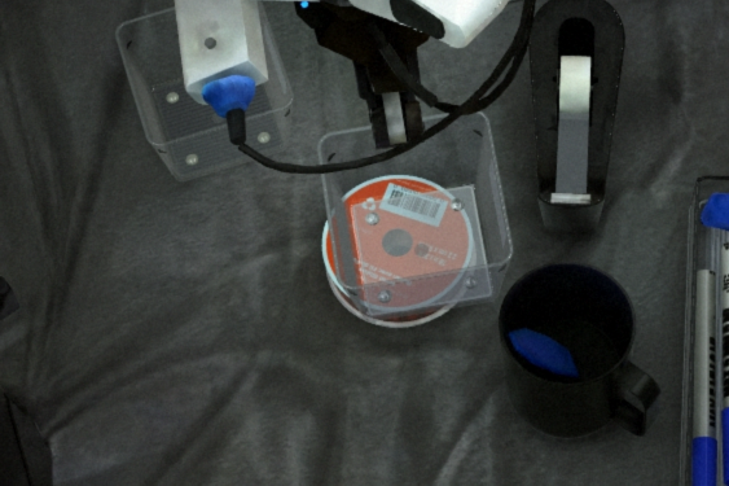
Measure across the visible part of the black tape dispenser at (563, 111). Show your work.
Real size ≈ 5.5 cm
Opposite edges: (532, 107), (615, 118)
Apparent size = √((615 - 532)² + (118 - 107)²) = 84 px
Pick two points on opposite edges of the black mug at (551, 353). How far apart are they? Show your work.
Real size ≈ 8.0 cm
Opposite edges: (502, 359), (634, 345)
Apparent size = √((634 - 502)² + (359 - 345)²) = 133 px
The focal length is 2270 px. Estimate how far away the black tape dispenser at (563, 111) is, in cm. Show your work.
Depth = focal length · real size / apparent size = 2270 · 5.5 / 84 = 148.6 cm
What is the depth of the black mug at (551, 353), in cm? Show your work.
Depth = focal length · real size / apparent size = 2270 · 8.0 / 133 = 136.5 cm
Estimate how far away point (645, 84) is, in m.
1.560
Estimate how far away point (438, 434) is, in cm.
145.2
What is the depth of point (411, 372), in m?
1.471
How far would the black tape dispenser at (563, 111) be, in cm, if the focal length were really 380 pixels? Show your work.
Depth = focal length · real size / apparent size = 380 · 5.5 / 84 = 24.9 cm
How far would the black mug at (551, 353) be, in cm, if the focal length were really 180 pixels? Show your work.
Depth = focal length · real size / apparent size = 180 · 8.0 / 133 = 10.8 cm
